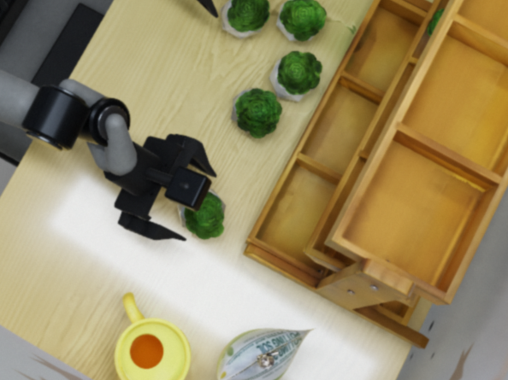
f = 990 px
Query: What's the actual width across the green succulent at [292, 18]?
Result: 0.07 meters.
Query: Give the depth of the wooden divider rack at [364, 224] relative to the camera.
Result: 1.03 meters.
Query: What's the straight distance from the wooden divider rack at [364, 224] over to the green succulent at [292, 18]?
Result: 0.45 meters.
